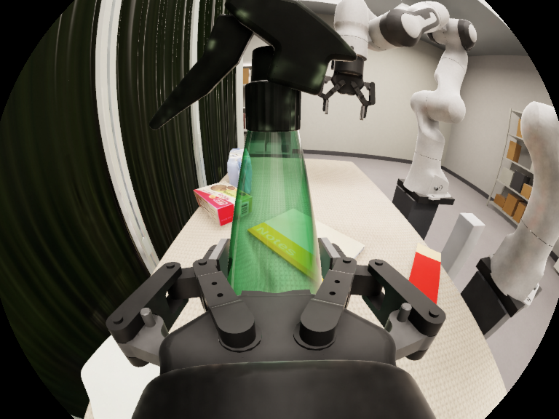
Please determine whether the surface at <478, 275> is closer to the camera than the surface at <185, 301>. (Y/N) N
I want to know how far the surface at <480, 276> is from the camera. 285 millimeters
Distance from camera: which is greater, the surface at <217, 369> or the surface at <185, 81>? the surface at <185, 81>
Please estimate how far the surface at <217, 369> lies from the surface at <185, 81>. 102 millimeters
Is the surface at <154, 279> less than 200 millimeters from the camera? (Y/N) Y
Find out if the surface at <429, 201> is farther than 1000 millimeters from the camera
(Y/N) N
